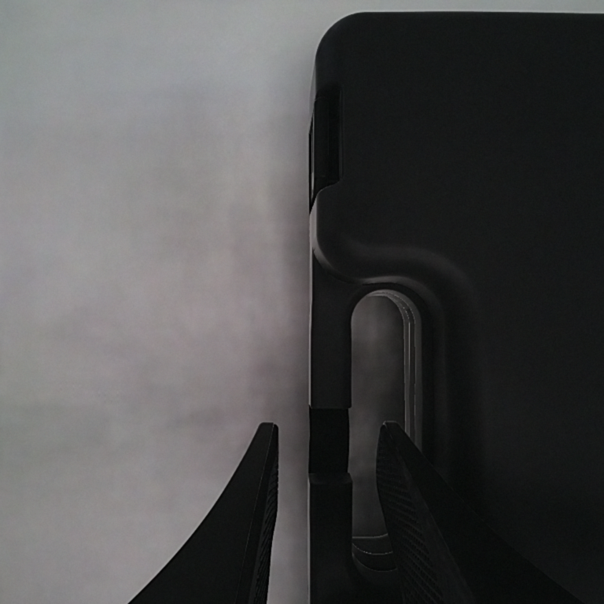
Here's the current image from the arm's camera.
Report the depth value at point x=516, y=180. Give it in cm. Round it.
Estimated at 10 cm.
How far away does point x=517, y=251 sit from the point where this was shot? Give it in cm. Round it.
Maybe 10 cm.
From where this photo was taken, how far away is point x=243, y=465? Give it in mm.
89 mm from the camera.
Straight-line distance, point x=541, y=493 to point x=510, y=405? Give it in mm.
Estimated: 23 mm.
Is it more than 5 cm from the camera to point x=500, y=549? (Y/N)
Y
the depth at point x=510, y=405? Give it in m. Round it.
Maybe 0.09 m.
